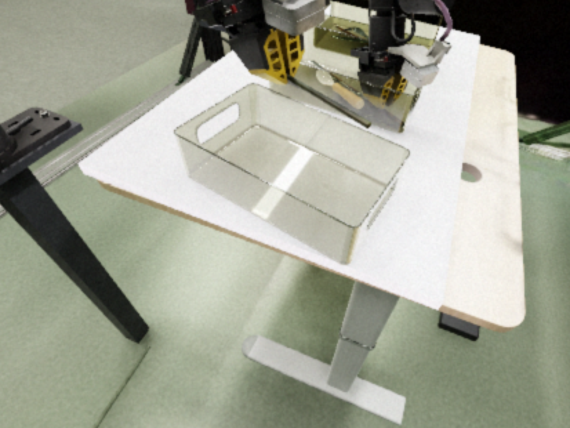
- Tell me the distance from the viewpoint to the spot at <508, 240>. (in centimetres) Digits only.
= 43.7
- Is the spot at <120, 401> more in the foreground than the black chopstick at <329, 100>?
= No
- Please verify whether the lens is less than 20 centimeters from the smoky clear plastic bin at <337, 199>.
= No
